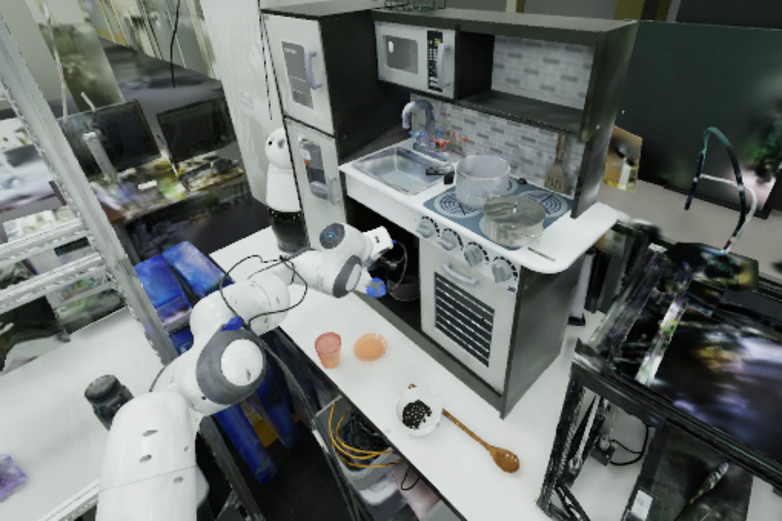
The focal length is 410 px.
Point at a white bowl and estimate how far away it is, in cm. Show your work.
Position in the image: (404, 397)
Edges: (407, 431), (428, 389)
Apparent size = sqrt((428 - 407)**2 + (431 - 389)**2) = 47 px
Physical size ~ 12.0 cm
Depth = focal length * physical size / apparent size = 410 * 12.0 / 47 = 104.7 cm
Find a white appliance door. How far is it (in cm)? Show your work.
Position in the image: (304, 37)
Edges: (290, 16), (312, 125)
Apparent size = sqrt((312 - 290)**2 + (125 - 16)**2) = 111 px
Physical size ~ 28.4 cm
Depth = focal length * physical size / apparent size = 410 * 28.4 / 111 = 104.9 cm
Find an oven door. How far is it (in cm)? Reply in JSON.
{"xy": [457, 288], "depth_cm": 98.6}
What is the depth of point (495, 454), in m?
0.955
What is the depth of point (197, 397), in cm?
60.4
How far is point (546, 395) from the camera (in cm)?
108.8
